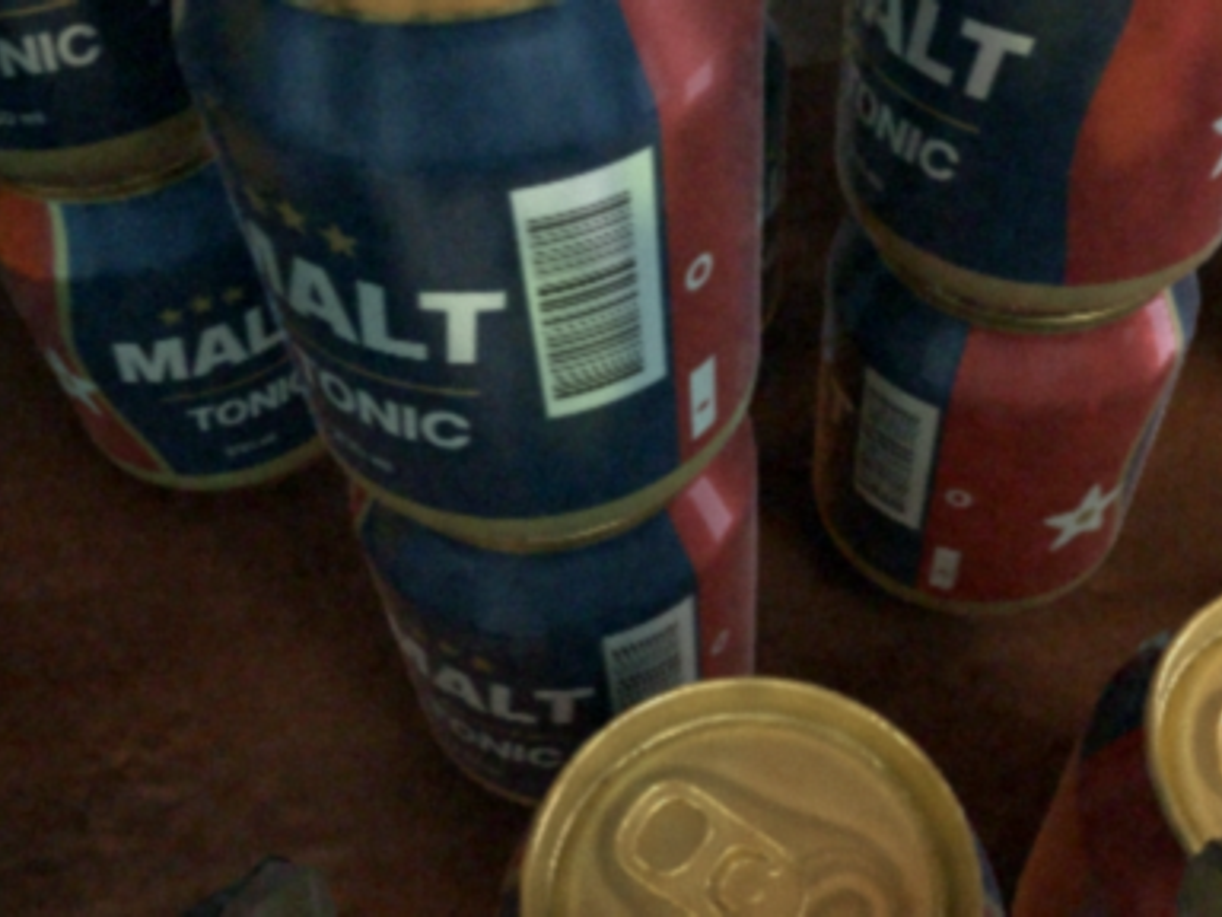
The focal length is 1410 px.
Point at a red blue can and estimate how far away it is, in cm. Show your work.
Location: (1023, 476)
Edge pixels: (818, 397), (1145, 455)
Size in pixels = √((1145 - 818)² + (455 - 397)²) = 332 px
Physical size ≈ 6.0 cm
Distance from the camera = focal length · physical size / size in pixels = 1410 · 6.0 / 332 = 25.5 cm
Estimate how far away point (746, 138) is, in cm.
15.8
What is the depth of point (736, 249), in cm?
16.8
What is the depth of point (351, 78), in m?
0.133
